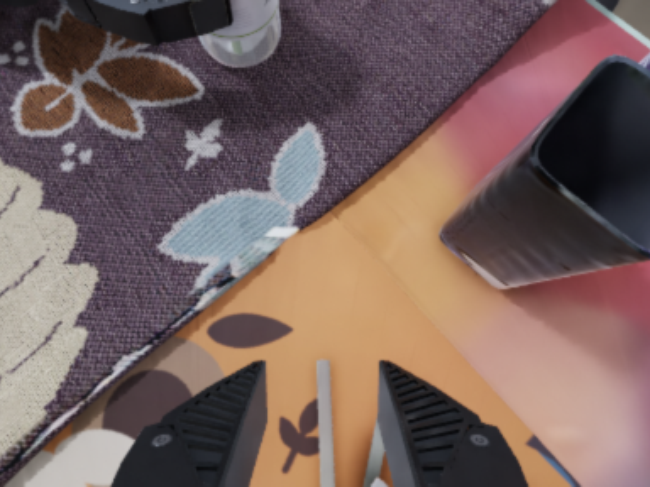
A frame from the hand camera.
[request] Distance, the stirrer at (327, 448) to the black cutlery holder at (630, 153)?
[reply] 22.8 cm
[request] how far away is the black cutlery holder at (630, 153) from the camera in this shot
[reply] It's about 18.4 cm away.
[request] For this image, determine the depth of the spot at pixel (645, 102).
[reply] It's 16.3 cm away.
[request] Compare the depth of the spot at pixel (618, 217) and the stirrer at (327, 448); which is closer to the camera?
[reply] That would be the spot at pixel (618, 217).
